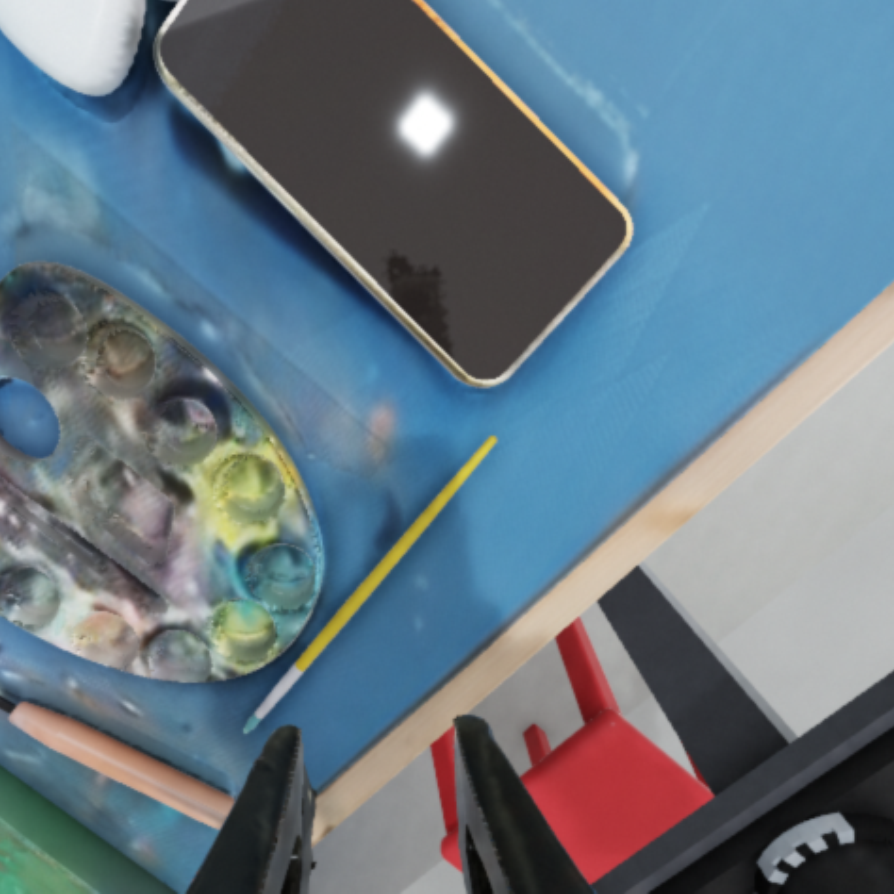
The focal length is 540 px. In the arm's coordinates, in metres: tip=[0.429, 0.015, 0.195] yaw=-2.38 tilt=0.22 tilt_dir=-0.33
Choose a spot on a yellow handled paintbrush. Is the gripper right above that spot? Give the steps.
Yellow handled paintbrush: at (334, 627)
Spot straight below the gripper: (401, 492)
Gap right in the image ≈ -0.029 m
Gap up in the image ≈ -0.055 m
Image right, in the arm's axes = (cos(yaw), sin(yaw)) = (cos(-2.38), sin(-2.38)) = (-0.724, -0.690)
Image up, in the arm's axes = (-sin(yaw), cos(yaw)) = (0.690, -0.724)
Move = gap right × image right + gap up × image up = -0.029 × (-0.724, -0.690) + (-0.055) × (0.690, -0.724) = (-0.017, 0.060) m
Target = tip + move = (0.429, 0.015) + (-0.017, 0.060) = (0.412, 0.075) m
Distance to move = √((-0.017)² + 0.060²) = 0.062 m
Lined up (within 0.02 m)? 0.062 ≥ 0.02, so no
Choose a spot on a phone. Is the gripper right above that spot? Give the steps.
Phone: at (419, 110)
Spot straight below the gripper: (401, 492)
Gap right in the image ≈ 0.010 m
Gap up in the image ≈ 0.130 m
Image right, in the arm's axes = (cos(yaw), sin(yaw)) = (cos(-2.38), sin(-2.38)) = (-0.724, -0.690)
Image up, in the arm's axes = (-sin(yaw), cos(yaw)) = (0.690, -0.724)
Move = gap right × image right + gap up × image up = 0.010 × (-0.724, -0.690) + 0.130 × (0.690, -0.724) = (0.082, -0.101) m
Target = tip + move = (0.429, 0.015) + (0.082, -0.101) = (0.511, -0.086) m
Distance to move = √(0.082² + (-0.101)²) = 0.130 m
Lined up (within 0.02 m)? 0.130 ≥ 0.02, so no
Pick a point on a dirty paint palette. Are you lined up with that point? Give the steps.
Dirty paint palette: at (93, 546)
Spot straight below the gripper: (401, 492)
Gap right in the image ≈ -0.128 m
Gap up in the image ≈ -0.018 m
Image right, in the arm's axes = (cos(yaw), sin(yaw)) = (cos(-2.38), sin(-2.38)) = (-0.724, -0.690)
Image up, in the arm's axes = (-sin(yaw), cos(yaw)) = (0.690, -0.724)
Move = gap right × image right + gap up × image up = -0.128 × (-0.724, -0.690) + (-0.018) × (0.690, -0.724) = (0.080, 0.101) m
Target = tip + move = (0.429, 0.015) + (0.080, 0.101) = (0.509, 0.116) m
Distance to move = √(0.080² + 0.101²) = 0.129 m
Lined up (within 0.02 m)? 0.129 ≥ 0.02, so no
